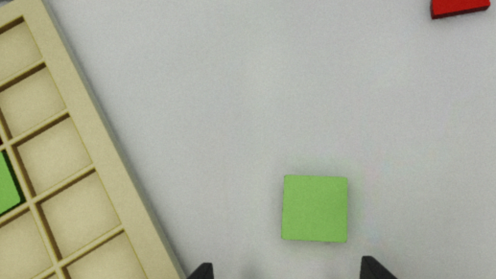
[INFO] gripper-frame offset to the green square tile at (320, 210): 1.4 cm to the right, 0.2 cm up, 3.2 cm forward
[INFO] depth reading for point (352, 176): 14.8 cm
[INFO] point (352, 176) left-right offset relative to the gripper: 2.7 cm to the right
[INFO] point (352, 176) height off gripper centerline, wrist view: 1.0 cm up
